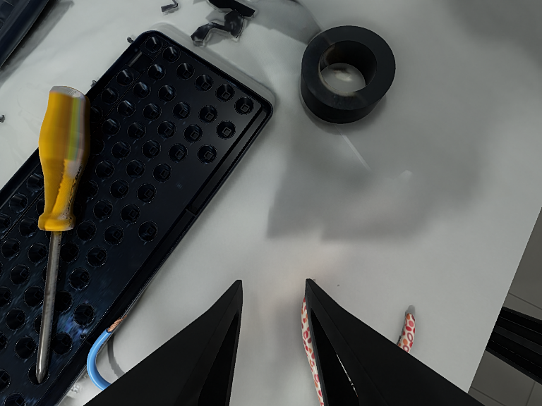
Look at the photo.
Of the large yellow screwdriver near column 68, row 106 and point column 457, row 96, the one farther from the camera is point column 457, row 96.
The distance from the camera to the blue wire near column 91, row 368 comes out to 5 inches.
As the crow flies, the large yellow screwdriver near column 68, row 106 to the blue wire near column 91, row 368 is 7 inches.
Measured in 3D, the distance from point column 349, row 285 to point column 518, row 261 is 5 inches.
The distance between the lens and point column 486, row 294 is 5 inches.
